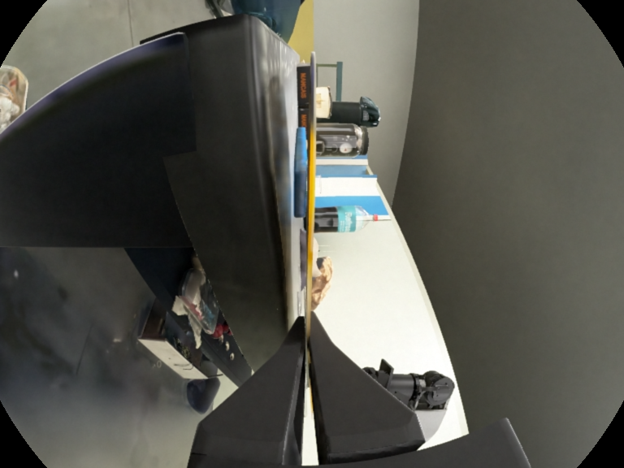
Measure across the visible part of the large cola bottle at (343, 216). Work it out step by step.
Physical size ≈ 11.2 cm
Edges: (343, 205), (343, 232)
Size in the image = 232 − 205 = 27 px
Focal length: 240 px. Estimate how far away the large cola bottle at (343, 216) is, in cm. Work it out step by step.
Depth = focal length × physical size ÷ size in the image = 240 × 11.2 ÷ 27 = 99.6 cm
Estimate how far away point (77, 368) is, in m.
0.64
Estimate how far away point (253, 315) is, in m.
0.13
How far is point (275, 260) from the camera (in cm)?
9.9
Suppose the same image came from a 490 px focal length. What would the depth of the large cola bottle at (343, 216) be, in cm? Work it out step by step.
Depth = focal length × physical size ÷ size in the image = 490 × 11.2 ÷ 27 = 203.3 cm
